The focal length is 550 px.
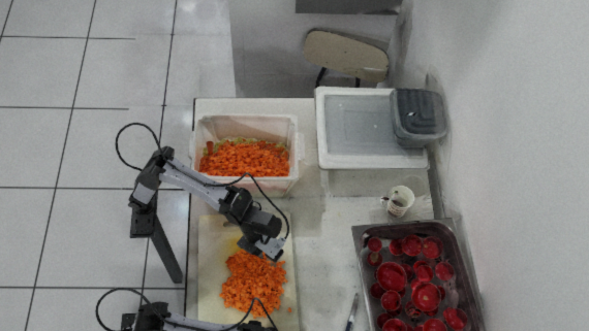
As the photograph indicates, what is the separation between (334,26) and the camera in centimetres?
232.7

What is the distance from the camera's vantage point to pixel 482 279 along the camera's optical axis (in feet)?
5.31

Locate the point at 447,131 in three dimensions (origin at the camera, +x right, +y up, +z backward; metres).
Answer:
(0.519, 0.115, -1.886)

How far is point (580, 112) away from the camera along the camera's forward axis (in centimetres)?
111.9

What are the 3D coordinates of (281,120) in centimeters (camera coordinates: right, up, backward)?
(-4.4, 15.3, -186.4)

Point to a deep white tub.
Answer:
(206, 131)

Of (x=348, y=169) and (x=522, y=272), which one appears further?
(x=348, y=169)

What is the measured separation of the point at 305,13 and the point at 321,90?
433 millimetres

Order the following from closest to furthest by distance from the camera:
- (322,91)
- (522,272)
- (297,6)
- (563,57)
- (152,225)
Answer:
(563,57)
(522,272)
(152,225)
(322,91)
(297,6)

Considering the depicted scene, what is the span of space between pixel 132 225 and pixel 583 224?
51.39 inches

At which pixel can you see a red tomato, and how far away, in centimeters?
(426,300), 163.4 centimeters

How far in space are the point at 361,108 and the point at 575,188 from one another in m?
0.94

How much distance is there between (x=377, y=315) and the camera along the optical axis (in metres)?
1.73

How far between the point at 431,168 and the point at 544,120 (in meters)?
0.82

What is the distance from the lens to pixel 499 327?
150.7 centimetres

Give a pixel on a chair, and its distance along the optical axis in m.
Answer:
(317,52), 2.403 m

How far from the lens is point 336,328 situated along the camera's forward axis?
66.99 inches

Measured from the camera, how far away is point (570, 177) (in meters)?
1.16

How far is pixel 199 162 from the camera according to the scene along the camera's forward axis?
1.87m
